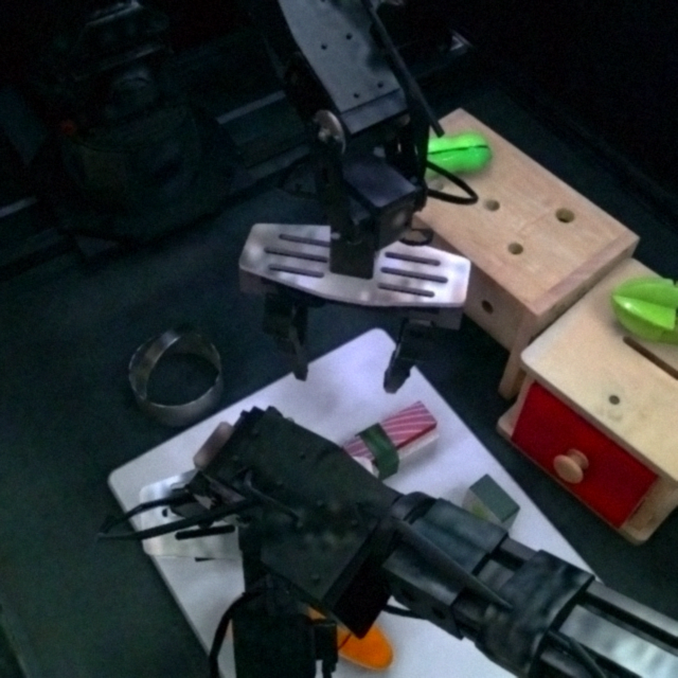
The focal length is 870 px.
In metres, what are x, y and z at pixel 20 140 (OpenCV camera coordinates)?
(-0.331, -0.206, 0.904)

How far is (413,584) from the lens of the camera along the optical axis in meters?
0.350

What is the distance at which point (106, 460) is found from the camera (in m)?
0.722

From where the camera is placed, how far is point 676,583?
2.217 feet

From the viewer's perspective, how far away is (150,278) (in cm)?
83.4

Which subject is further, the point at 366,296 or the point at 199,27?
the point at 199,27

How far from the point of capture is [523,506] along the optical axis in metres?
0.700

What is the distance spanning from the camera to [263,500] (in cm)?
38.3

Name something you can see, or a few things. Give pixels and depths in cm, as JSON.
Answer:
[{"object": "green toy vegetable", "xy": [644, 300], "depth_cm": 64.8}, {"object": "biscuit cutter", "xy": [144, 364], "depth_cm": 70.1}]

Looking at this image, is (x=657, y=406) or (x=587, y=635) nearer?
(x=587, y=635)

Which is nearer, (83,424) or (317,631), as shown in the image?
(317,631)

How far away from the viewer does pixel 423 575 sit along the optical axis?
0.352 m

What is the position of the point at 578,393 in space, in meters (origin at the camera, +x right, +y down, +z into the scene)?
(0.177, 0.040, 0.641)

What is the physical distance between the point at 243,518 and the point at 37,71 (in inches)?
24.80

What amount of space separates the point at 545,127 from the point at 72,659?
72.0 centimetres

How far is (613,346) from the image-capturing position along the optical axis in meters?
0.666

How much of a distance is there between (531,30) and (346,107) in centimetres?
57.6

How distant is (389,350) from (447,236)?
0.424 ft
